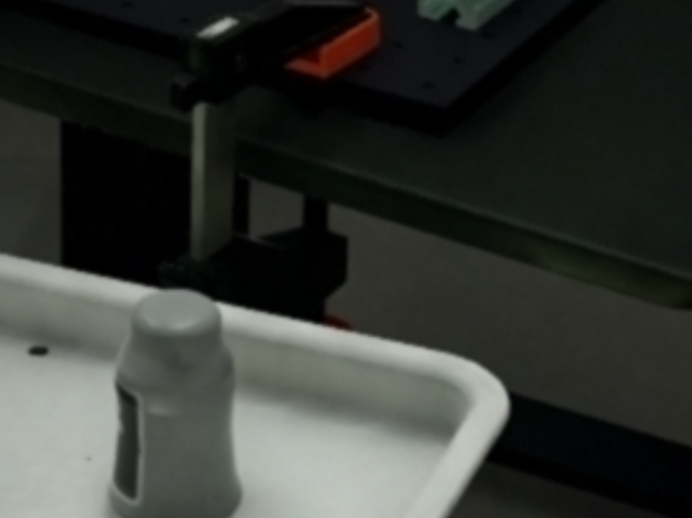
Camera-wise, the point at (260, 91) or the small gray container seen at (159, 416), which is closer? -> The small gray container seen at (159, 416).
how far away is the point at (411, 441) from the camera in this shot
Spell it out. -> Thirty-seven inches.
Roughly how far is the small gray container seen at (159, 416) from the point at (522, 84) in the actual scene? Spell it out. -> Ten inches.
